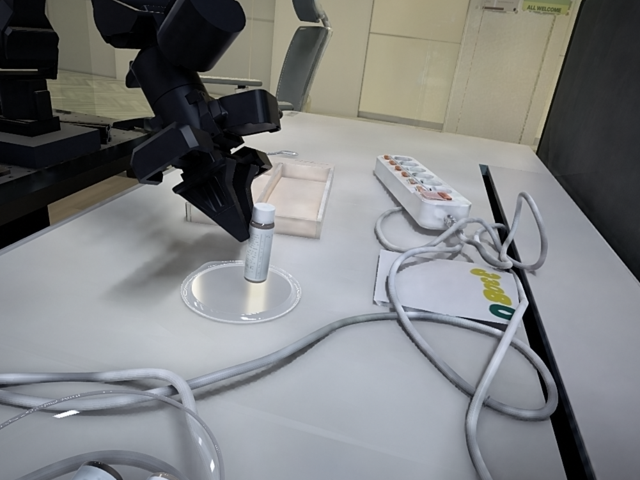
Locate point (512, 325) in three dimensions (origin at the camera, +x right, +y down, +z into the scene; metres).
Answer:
(0.167, 0.074, 0.412)

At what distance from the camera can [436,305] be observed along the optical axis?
1.611 feet

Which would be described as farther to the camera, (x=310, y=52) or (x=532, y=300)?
(x=310, y=52)

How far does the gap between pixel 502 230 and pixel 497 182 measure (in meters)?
0.259

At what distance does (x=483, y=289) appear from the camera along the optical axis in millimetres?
514

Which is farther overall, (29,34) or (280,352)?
(29,34)

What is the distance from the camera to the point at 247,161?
1.770 ft

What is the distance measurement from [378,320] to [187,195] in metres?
0.219

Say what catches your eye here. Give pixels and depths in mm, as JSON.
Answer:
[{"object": "clear plastic lid", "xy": [213, 298], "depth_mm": 463}, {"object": "small bottle", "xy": [255, 254], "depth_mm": 454}, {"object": "white power strip", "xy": [443, 204], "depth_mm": 659}, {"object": "chair", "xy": [299, 57], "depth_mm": 2152}, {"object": "light grey cable", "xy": [185, 395], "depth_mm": 302}]

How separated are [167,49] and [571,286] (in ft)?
1.709

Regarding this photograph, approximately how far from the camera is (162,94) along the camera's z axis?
447 mm

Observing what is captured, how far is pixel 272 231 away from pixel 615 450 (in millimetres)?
323

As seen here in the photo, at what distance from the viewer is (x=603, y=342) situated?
474 millimetres

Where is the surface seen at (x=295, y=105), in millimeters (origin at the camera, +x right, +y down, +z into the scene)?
(-113, -606, 2139)

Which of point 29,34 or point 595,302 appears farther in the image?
point 29,34

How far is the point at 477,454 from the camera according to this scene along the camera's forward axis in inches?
12.73

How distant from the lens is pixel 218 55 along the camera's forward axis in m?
0.430

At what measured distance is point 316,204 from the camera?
74.6cm
